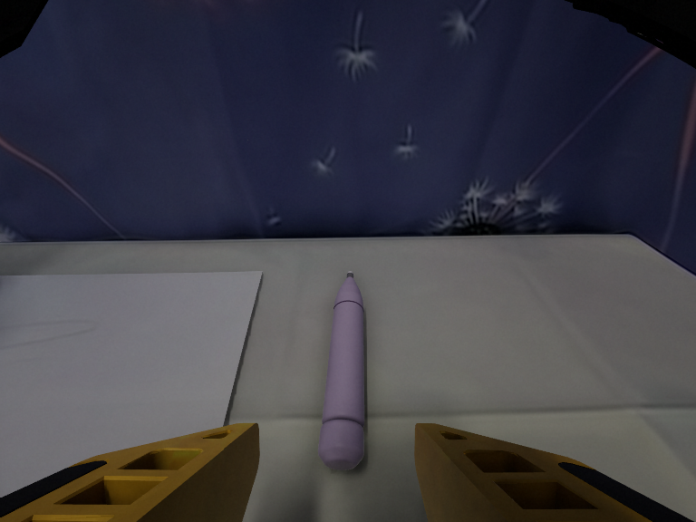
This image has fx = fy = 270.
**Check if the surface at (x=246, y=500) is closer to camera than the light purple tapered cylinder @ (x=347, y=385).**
Yep.

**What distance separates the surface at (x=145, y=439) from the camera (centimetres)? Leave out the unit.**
13.7

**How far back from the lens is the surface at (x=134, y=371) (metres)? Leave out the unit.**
0.167

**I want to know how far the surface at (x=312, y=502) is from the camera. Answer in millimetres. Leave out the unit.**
121

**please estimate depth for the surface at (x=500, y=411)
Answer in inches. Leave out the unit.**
6.0

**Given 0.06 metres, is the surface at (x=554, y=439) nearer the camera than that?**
Nope.

